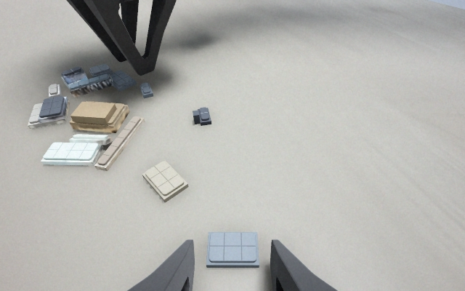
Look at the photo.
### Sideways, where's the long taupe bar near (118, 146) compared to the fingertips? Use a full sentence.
Taken left-right from the claw, the long taupe bar near (118, 146) is located 2.8 inches left.

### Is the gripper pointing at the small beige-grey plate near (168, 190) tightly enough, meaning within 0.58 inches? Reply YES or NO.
NO

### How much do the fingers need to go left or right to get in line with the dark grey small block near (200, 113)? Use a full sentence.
With respect to the gripper tips, the lateral displacement of the dark grey small block near (200, 113) is 0.9 inches left.

